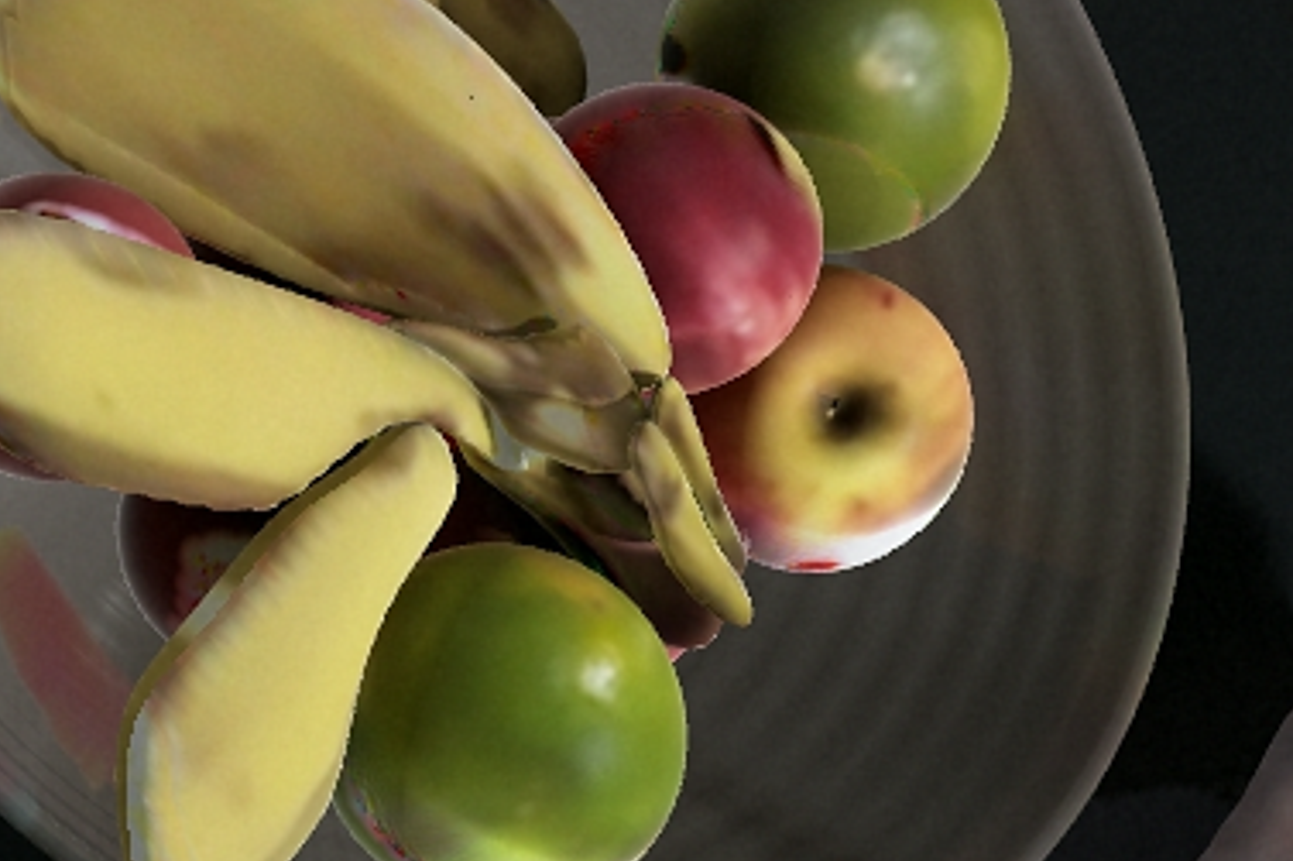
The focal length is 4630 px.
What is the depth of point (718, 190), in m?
0.93
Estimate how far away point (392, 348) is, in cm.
91.1
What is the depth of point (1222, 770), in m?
1.09
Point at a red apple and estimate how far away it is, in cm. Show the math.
Position in the image: (708, 258)
Opposite edges: (651, 82), (769, 352)
Size in pixels = √((769 − 651)² + (352 − 82)²) = 295 px
Physical size ≈ 6.1 cm
Depth = focal length × physical size / size in pixels = 4630 × 6.1 / 295 = 95.7 cm
